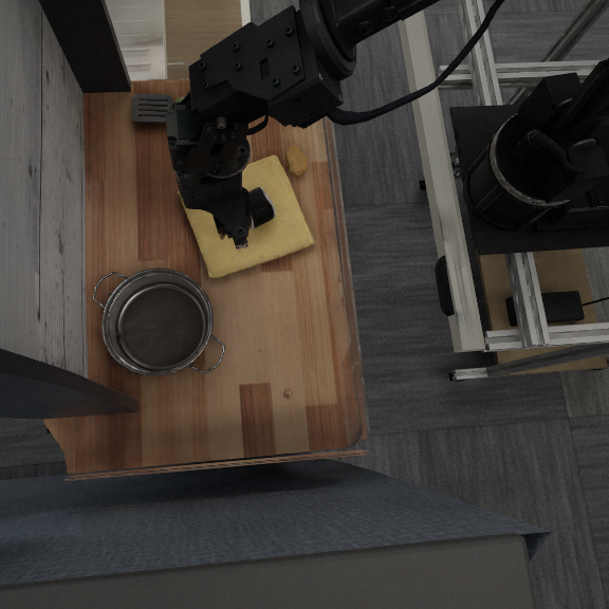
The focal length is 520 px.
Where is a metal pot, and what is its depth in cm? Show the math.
Pixel: (164, 327)
Opposite edges: (101, 326), (213, 318)
Apparent span = sqrt((213 - 101)^2 + (326 - 318)^2) = 112 px
Actual span ≈ 10.1 cm
Distance from the camera = focal length * actual span / apparent span = 520 * 10.1 / 112 = 46.9 cm
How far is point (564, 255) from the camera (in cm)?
110.0
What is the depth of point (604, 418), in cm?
111.3
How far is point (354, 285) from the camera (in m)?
1.149
